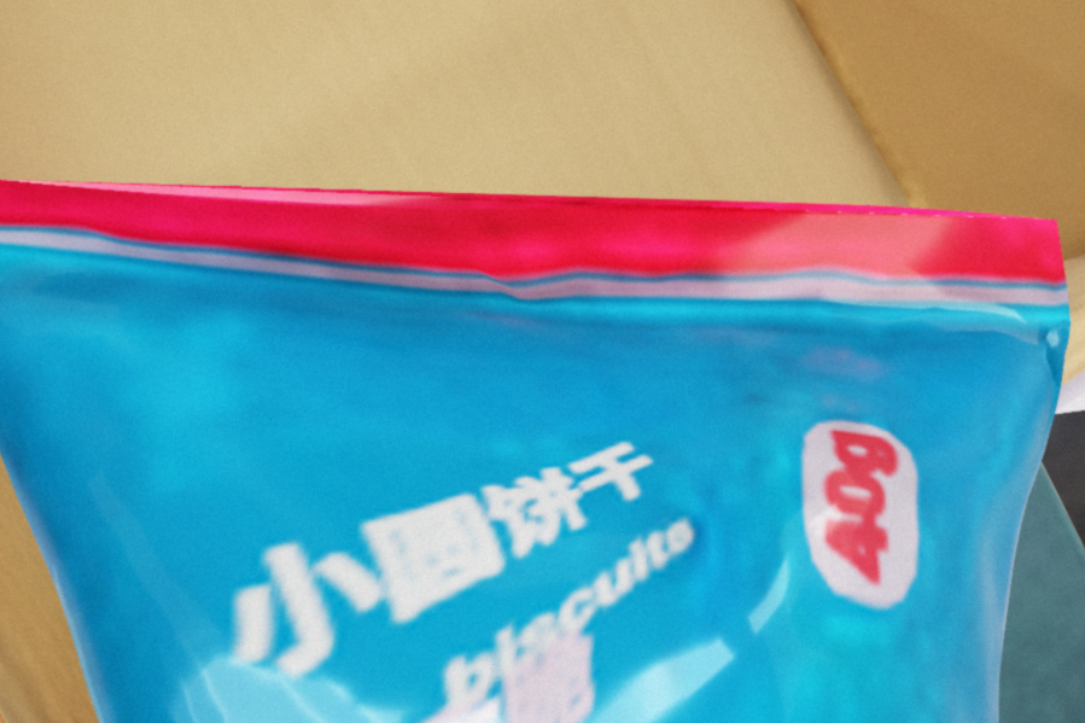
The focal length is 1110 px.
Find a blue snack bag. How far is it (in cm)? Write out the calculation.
Location: (738, 560)
Opposite edges: (71, 634), (1000, 663)
Span in pixels = sqrt((1000 - 71)^2 + (663 - 634)^2) = 929 px
Actual span: about 8.9 cm
Distance = focal length * actual span / span in pixels = 1110 * 8.9 / 929 = 10.6 cm
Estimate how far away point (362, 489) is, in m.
0.101
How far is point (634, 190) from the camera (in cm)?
31.5
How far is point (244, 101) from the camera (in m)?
0.296
